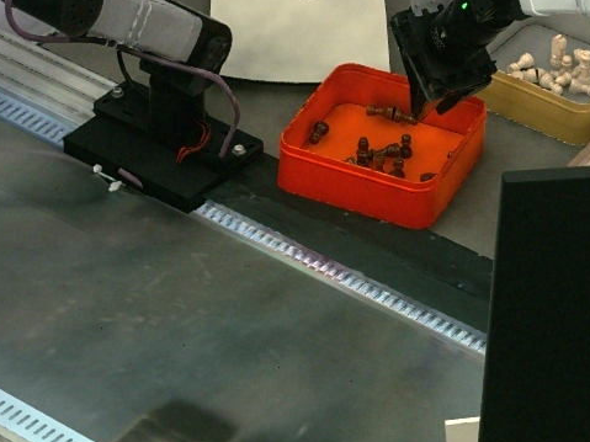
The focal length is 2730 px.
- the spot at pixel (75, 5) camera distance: 9.0 feet.
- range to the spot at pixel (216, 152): 9.9 feet.
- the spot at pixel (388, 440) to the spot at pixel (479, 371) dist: 0.5 feet.
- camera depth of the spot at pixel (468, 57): 9.3 feet.
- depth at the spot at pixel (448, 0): 9.4 feet.
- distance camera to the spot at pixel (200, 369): 9.1 feet.
